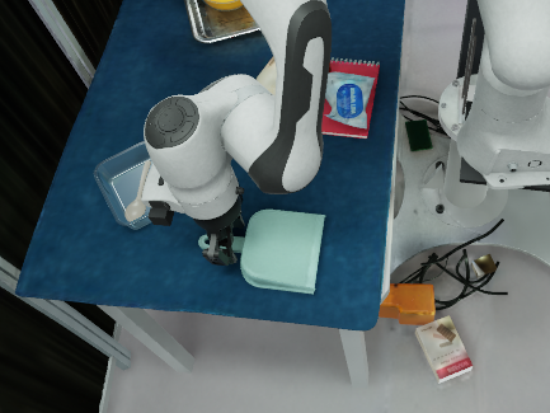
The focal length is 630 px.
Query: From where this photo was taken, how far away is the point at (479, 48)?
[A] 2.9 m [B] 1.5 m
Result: [B] 1.5 m
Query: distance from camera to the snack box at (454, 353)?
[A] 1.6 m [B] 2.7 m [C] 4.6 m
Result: [A] 1.6 m
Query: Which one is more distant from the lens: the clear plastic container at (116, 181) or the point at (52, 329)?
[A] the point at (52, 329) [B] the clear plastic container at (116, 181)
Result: [A] the point at (52, 329)
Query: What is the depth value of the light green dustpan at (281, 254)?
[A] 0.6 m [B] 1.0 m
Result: [B] 1.0 m
